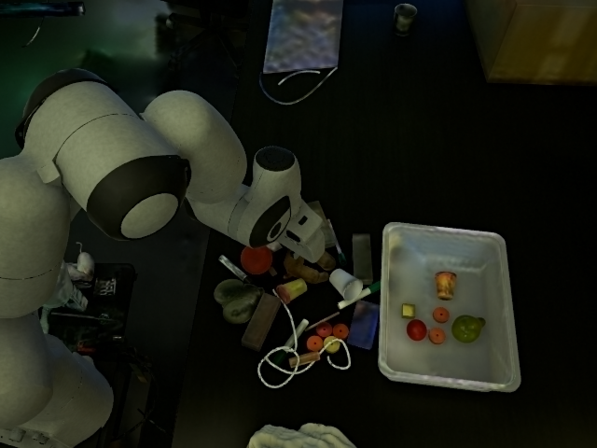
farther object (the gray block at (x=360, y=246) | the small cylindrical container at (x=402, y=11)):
small cylindrical container
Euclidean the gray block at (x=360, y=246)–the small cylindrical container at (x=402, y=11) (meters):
0.92
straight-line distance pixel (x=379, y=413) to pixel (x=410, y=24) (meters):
1.24
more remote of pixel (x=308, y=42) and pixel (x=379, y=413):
pixel (x=308, y=42)
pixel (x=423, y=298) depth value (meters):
1.27
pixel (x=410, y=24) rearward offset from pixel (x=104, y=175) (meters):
1.23
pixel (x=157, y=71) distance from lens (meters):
2.77
